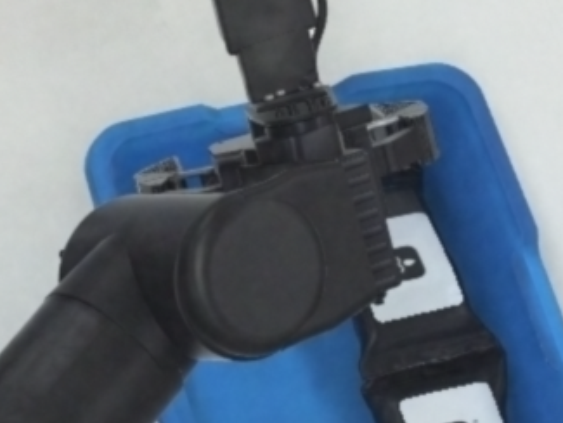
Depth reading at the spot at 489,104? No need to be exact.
2.3 meters
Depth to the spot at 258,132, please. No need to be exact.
1.8 meters
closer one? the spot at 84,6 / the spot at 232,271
The spot at 232,271
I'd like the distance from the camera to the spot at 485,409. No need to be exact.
2.1 meters
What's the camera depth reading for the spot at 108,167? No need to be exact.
2.1 meters
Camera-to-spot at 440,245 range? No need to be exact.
2.2 meters
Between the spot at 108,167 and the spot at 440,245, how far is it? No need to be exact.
0.2 meters
